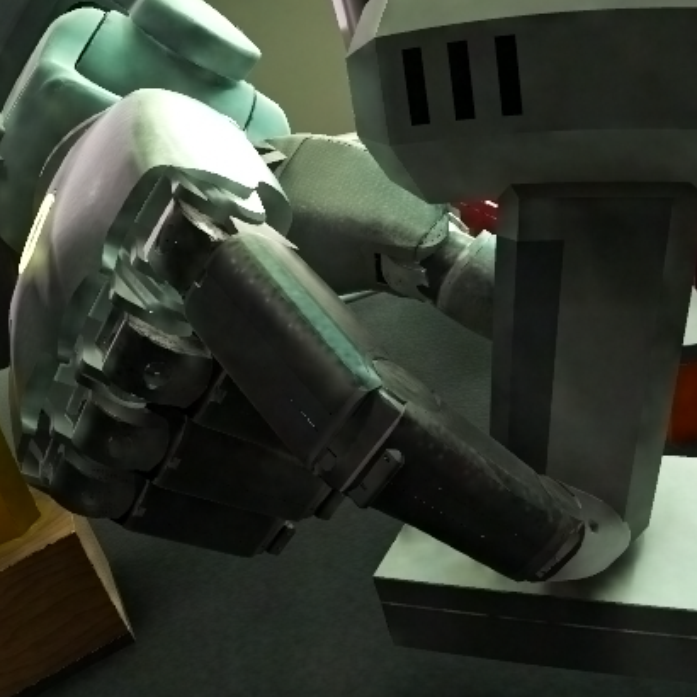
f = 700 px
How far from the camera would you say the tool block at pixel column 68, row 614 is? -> ~210 millimeters
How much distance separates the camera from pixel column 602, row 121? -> ~91 millimeters
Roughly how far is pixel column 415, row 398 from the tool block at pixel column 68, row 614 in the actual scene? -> ~172 millimeters
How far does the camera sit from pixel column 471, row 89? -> ~98 millimeters
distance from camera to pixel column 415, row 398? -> ~96 millimeters
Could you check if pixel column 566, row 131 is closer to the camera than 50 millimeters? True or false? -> false
